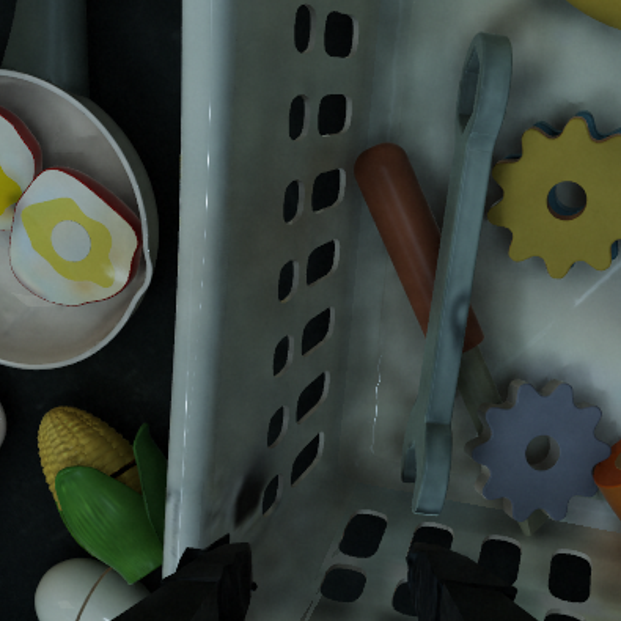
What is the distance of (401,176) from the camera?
1.102 feet

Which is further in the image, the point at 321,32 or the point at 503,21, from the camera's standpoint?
the point at 503,21

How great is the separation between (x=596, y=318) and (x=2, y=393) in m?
0.260

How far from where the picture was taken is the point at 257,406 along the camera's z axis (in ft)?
1.004

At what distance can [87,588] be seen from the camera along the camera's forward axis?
0.413m

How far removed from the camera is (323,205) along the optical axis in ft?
1.218

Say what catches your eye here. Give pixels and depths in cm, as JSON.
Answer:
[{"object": "halved toy food", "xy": [90, 252], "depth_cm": 37.4}, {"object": "yellow ring toy", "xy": [585, 151], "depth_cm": 31.4}]

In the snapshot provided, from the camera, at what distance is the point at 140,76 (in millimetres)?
378

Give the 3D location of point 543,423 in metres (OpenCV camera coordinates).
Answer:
(0.084, 0.041, 0.343)

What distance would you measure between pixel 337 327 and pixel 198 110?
0.427 feet

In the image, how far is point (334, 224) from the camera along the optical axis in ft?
1.114

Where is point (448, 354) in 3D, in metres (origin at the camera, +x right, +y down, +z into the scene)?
(0.047, 0.015, 0.323)

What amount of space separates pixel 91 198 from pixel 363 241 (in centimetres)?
10.3

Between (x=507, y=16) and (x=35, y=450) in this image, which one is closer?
(x=507, y=16)

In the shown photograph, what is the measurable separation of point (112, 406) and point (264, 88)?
0.197 meters

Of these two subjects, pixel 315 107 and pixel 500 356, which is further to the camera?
pixel 500 356

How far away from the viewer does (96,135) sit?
15.09 inches

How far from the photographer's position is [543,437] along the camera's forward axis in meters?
0.364
